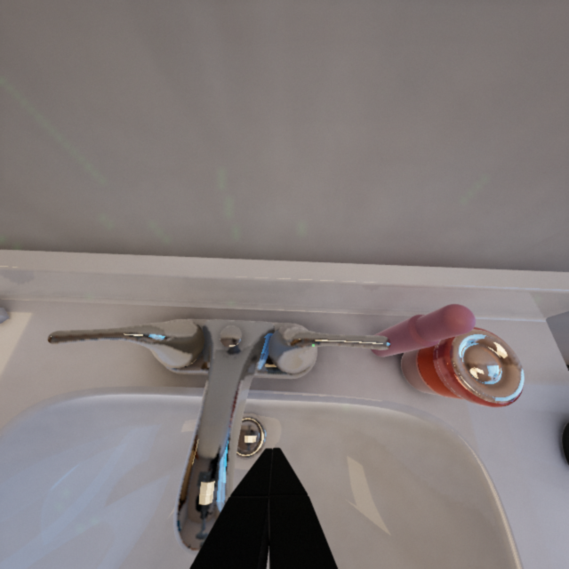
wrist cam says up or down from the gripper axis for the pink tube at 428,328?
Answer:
up
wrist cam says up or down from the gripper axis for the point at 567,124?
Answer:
up
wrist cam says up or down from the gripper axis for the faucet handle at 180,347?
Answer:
up
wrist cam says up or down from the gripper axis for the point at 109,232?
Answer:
up
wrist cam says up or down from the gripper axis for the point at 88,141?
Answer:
up
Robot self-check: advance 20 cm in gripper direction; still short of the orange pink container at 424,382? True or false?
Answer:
false
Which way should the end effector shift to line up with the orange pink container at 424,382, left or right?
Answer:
right
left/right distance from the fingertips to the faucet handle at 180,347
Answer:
left by 8 cm
